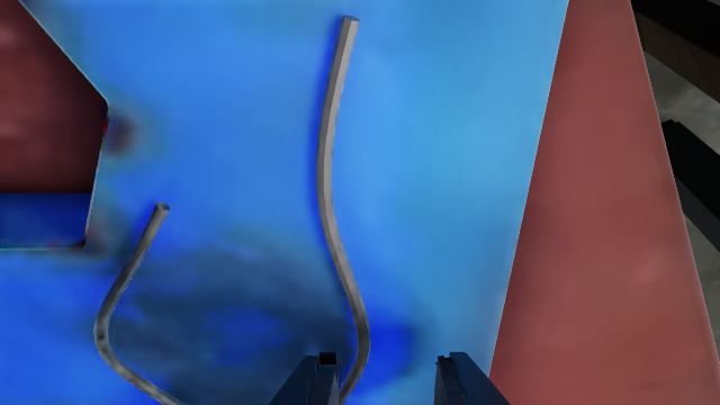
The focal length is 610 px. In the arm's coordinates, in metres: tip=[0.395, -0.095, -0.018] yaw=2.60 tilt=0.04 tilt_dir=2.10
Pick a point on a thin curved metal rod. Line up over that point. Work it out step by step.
Thin curved metal rod: at (351, 286)
Where the gripper would land: (383, 348)
Offset right in the picture ≈ -0.005 m
Offset up in the picture ≈ 0.016 m
Picture right, in the arm's axes = (cos(yaw), sin(yaw)) = (cos(2.60), sin(2.60)) = (-0.857, 0.516)
Picture up, in the arm's axes = (-sin(yaw), cos(yaw)) = (-0.516, -0.857)
Move = offset right × picture right + offset up × picture up = -0.005 × (-0.857, 0.516) + 0.016 × (-0.516, -0.857) = (-0.004, -0.016) m
New position = tip + move = (0.395, -0.095) + (-0.004, -0.016) = (0.391, -0.111) m
Length of the move = √((-0.004)² + (-0.016)²) = 0.016 m
Lined up before moving (within 0.02 m)? 0.016 < 0.02, so yes
